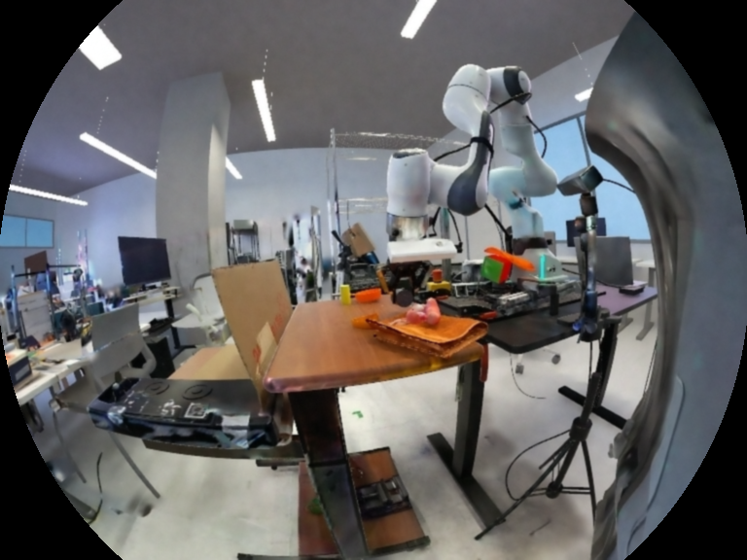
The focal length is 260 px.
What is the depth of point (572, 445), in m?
0.456
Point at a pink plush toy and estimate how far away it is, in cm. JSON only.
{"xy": [425, 311], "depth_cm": 45.5}
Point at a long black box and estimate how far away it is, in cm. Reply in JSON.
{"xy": [192, 423], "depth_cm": 29.7}
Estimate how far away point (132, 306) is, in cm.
81.8
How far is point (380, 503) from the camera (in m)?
0.652
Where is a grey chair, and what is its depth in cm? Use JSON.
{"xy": [119, 332], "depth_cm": 68.7}
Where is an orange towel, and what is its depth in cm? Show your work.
Position in the image: (450, 327)
Endpoints: (372, 328), (475, 341)
Size in the image = √((475 - 372)² + (341 - 328)²) = 104 px
Actual size ≈ 18.7 cm
Depth = focal length × actual size / size in the image = 260 × 18.7 / 104 = 46.8 cm
